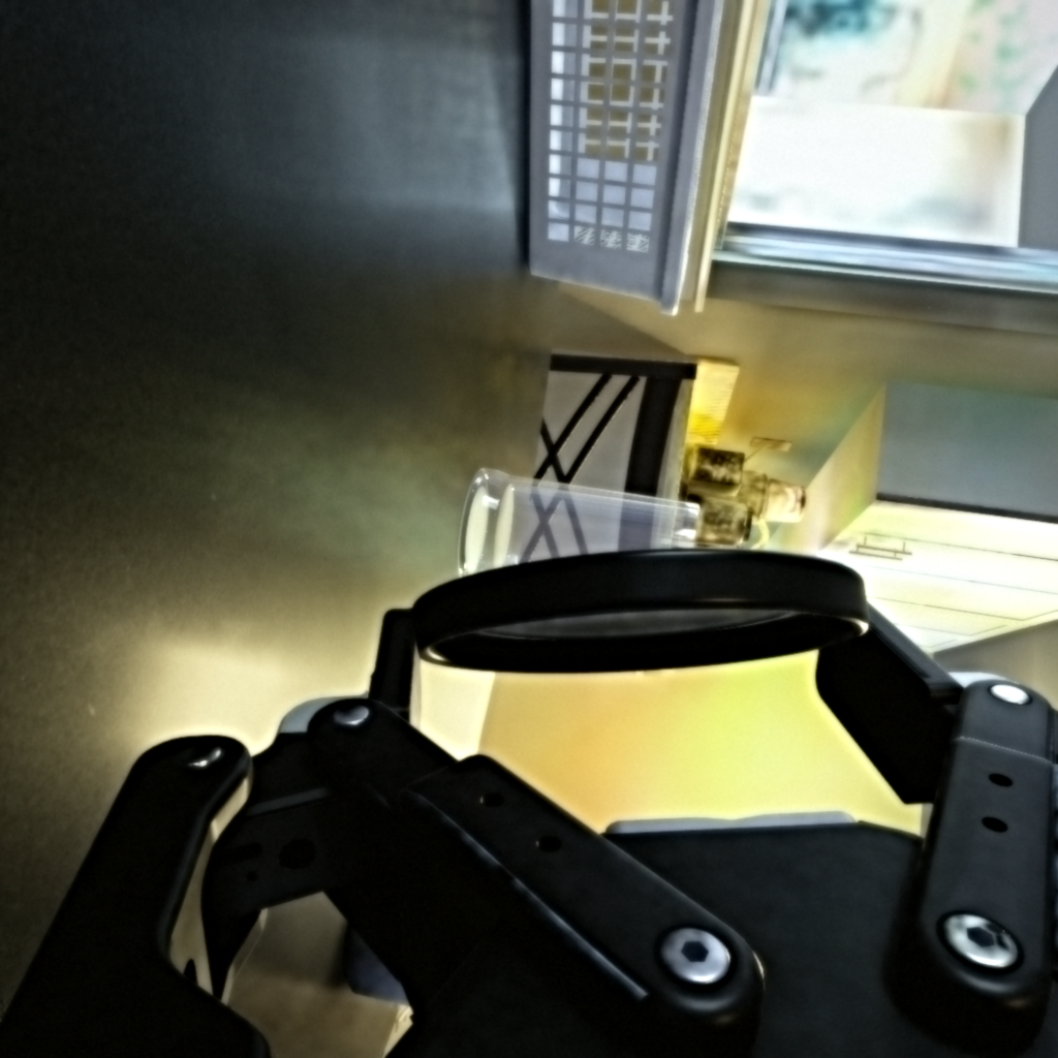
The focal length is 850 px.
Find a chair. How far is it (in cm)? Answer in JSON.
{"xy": [657, 404], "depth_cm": 128.2}
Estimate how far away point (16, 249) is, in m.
0.164
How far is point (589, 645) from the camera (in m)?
0.194
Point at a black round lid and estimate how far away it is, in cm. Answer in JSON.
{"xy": [778, 594], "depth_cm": 12.1}
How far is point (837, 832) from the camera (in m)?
0.097
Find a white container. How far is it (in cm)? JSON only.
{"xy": [619, 235], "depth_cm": 70.4}
